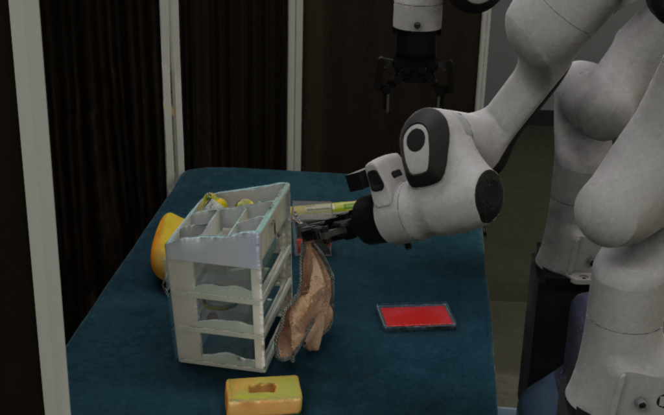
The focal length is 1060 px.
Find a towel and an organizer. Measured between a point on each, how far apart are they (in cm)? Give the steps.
Towel: at (307, 304), depth ≈ 164.8 cm
Organizer: at (205, 304), depth ≈ 166.4 cm
Gap across the image ≈ 16.0 cm
Depth gap = 166.4 − 164.8 = 1.6 cm
Straight-line distance = √(gap across the image² + depth gap²) = √(16.0² + 1.6²) = 16.1 cm
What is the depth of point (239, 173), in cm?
254.3
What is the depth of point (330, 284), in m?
1.719
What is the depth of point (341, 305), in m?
1.907
